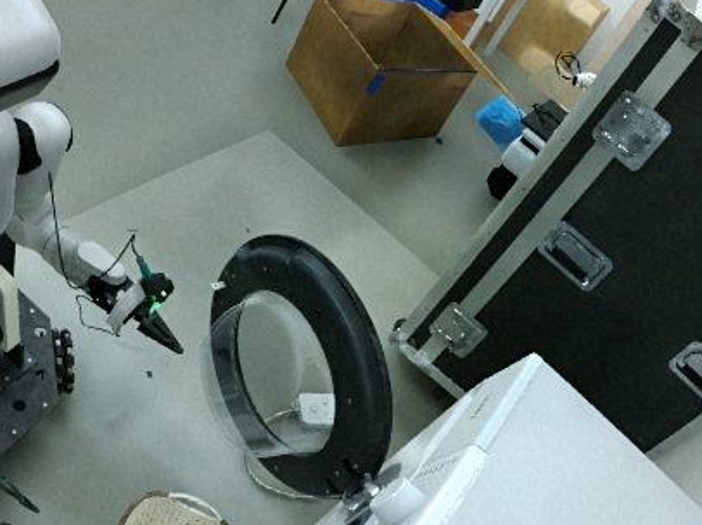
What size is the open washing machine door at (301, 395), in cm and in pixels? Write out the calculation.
True size ~ 47.1 cm
Edge pixels: (249, 240), (336, 499)
Apparent size = sqrt((336 - 249)**2 + (499 - 240)**2) = 273 px
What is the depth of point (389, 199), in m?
2.42
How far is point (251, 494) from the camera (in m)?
1.47
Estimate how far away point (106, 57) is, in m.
2.29
